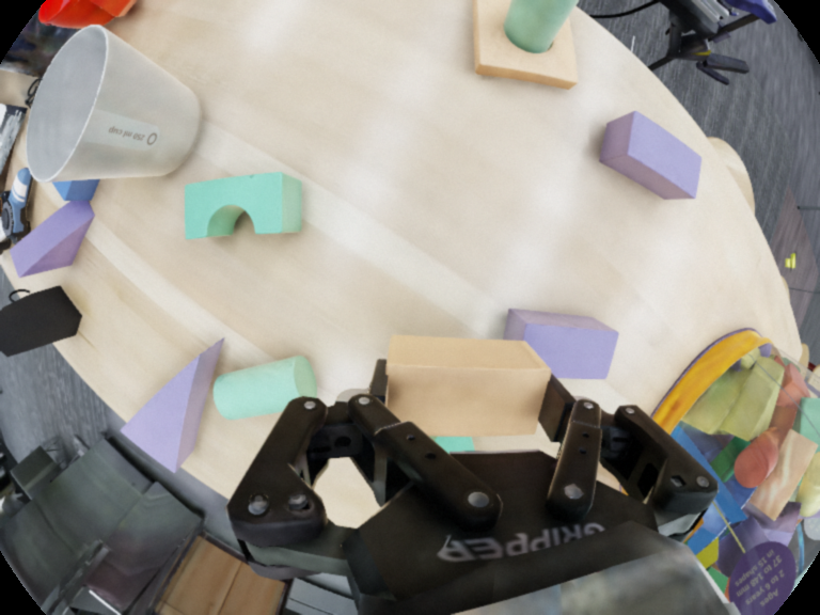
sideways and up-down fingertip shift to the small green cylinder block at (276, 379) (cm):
left 11.8; down 2.5
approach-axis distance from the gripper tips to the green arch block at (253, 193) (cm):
3.5
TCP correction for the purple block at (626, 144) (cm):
right 12.0; up 13.8
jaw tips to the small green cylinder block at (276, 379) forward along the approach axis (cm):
3.6
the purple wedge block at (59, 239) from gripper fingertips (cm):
37.6
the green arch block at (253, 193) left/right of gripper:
left
